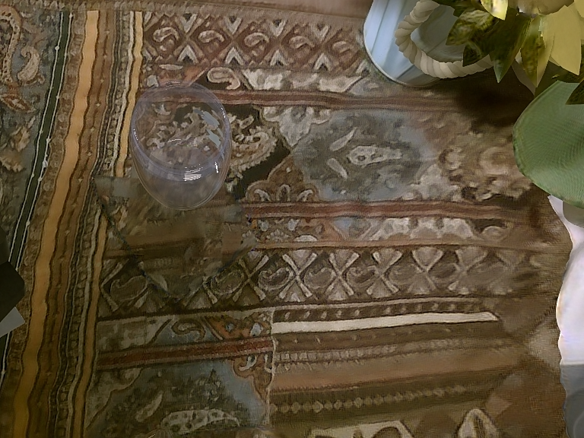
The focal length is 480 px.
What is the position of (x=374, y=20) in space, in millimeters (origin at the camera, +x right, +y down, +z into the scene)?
(75, -181, 438)

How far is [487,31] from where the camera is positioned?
0.854 feet

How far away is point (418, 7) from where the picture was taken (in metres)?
0.332

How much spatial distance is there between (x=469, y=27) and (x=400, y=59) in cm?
17.4

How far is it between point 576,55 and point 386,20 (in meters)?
0.216

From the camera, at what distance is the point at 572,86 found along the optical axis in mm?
303

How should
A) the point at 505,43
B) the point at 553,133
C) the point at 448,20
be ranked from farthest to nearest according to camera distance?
the point at 448,20, the point at 553,133, the point at 505,43

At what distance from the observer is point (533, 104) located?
0.308 metres

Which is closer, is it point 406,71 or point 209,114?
point 209,114

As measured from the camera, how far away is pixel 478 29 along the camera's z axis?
0.858 ft

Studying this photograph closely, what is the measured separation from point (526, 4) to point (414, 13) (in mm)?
112

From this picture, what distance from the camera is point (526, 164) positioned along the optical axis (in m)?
0.315

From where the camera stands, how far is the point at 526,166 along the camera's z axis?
0.316m

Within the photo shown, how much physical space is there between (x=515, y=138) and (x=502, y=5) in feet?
0.338

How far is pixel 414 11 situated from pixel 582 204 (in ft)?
0.587

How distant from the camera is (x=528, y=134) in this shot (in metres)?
0.312

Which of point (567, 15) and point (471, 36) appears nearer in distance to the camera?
point (567, 15)

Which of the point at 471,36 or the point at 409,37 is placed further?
the point at 409,37

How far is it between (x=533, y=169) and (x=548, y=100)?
0.045 metres

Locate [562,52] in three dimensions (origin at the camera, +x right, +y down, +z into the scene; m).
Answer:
(0.131, -0.081, 0.232)

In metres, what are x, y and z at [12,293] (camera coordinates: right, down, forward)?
(-0.132, 0.035, 0.226)

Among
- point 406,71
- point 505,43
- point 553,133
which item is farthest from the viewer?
point 406,71

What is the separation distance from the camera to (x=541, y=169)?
1.041 ft
